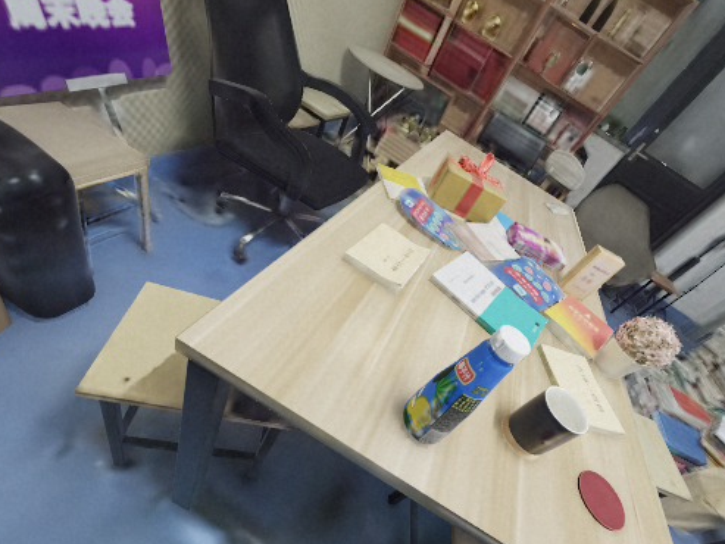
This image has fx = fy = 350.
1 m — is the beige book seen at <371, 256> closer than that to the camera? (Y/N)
Y.
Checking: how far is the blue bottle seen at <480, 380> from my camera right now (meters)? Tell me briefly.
0.388 m.
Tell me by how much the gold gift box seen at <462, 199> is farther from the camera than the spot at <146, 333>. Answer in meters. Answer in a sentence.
The gold gift box seen at <462, 199> is farther by 0.309 m.
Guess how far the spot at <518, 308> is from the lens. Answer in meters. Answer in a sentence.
The camera is 0.830 m from the spot at <518, 308>.
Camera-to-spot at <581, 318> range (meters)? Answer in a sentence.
The depth is 0.904 m.
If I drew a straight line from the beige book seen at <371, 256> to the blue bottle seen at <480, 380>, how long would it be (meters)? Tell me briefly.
Best guess: 0.399 m.
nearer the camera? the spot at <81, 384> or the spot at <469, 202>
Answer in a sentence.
That would be the spot at <81, 384>.
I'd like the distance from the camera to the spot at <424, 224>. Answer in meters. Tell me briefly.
0.947 m.
